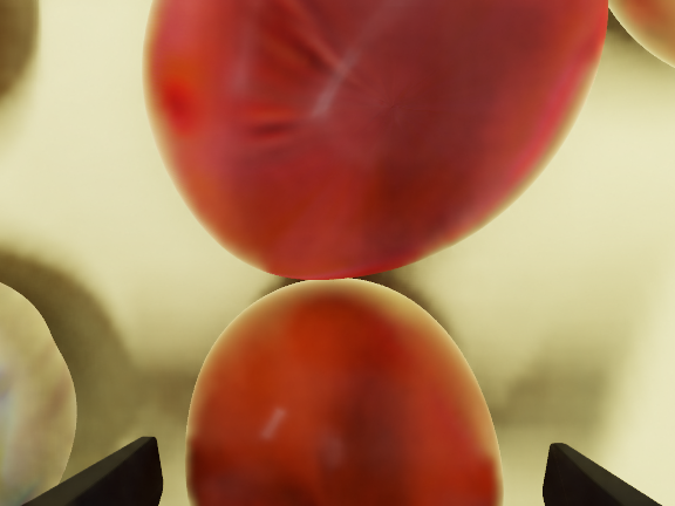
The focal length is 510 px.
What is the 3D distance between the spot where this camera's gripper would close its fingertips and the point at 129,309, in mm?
72

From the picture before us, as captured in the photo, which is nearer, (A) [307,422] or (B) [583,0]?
(B) [583,0]

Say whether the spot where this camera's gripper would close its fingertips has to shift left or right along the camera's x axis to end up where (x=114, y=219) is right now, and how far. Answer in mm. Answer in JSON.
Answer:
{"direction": "left", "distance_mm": 59}

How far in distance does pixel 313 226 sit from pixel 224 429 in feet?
0.135

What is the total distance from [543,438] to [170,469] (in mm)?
111

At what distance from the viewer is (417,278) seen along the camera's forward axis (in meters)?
0.132

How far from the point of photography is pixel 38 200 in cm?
13.0

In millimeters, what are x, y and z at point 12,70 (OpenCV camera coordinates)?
(-73, -41, 119)

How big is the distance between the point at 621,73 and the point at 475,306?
0.210 ft

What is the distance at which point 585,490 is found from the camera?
88 millimetres

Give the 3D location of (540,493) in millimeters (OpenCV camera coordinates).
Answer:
(62, 73, 154)

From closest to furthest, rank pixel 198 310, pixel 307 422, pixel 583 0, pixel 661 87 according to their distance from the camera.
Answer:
pixel 583 0 < pixel 307 422 < pixel 661 87 < pixel 198 310

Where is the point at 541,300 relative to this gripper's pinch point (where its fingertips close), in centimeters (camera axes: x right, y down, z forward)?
(5.0, -3.3, 2.2)

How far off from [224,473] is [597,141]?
106 mm

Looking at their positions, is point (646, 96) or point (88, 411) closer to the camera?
point (646, 96)

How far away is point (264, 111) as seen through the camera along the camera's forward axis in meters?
0.062

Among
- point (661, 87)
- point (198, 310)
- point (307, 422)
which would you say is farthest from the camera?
point (198, 310)

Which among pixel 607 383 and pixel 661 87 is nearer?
pixel 661 87

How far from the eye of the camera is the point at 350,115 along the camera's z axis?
2.41 inches

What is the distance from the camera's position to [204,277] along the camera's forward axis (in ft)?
0.441

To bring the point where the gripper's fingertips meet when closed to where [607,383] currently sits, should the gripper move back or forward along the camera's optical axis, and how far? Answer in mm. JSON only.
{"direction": "forward", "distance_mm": 30}

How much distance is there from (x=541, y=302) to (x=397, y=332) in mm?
58

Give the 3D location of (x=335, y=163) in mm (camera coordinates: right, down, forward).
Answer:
(0, -11, 64)

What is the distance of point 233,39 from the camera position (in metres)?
0.061

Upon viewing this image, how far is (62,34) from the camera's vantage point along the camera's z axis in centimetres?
11.6

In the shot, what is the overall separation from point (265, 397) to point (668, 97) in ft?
0.356

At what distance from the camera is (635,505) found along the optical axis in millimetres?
77
